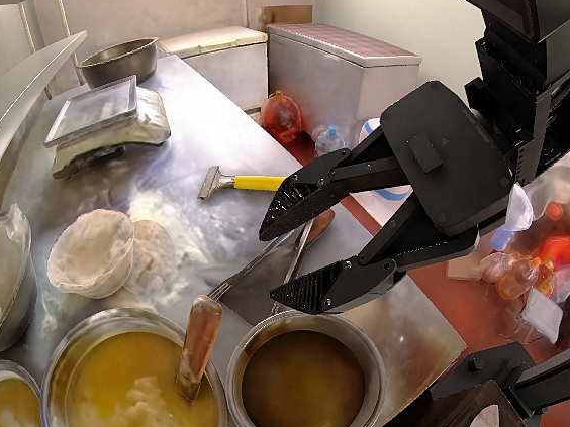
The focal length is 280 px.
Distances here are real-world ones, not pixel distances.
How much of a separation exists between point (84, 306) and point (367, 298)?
44.5 cm

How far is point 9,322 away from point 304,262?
0.50m

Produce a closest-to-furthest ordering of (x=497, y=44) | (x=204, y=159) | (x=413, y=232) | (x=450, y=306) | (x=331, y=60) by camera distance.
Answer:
(x=497, y=44) → (x=413, y=232) → (x=204, y=159) → (x=450, y=306) → (x=331, y=60)

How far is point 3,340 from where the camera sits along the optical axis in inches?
9.93

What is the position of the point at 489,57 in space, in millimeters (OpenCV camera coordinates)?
(92, -70, 88)

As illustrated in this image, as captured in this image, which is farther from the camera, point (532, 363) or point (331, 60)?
point (331, 60)

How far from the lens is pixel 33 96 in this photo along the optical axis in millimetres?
327

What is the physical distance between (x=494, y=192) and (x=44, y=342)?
57.3 centimetres

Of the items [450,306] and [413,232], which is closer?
[413,232]

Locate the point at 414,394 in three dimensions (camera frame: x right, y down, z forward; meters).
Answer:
(0.179, 0.241, 0.296)

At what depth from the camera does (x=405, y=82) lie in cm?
168.2

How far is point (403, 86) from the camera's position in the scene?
169.9cm

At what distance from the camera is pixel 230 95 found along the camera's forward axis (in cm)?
193.5

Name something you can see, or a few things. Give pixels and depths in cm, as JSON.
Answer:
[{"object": "small metal pot", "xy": [331, 390], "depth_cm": 26.0}, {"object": "pinkish white wedge", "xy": [489, 421], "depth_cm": 22.8}, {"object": "utensil", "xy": [192, 369], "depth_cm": 23.0}, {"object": "scale", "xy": [85, 119], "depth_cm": 55.4}]

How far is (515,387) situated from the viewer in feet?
2.03

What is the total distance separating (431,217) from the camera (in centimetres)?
11.8

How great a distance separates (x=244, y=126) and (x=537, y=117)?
0.71 metres

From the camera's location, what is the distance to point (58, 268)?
0.35 m
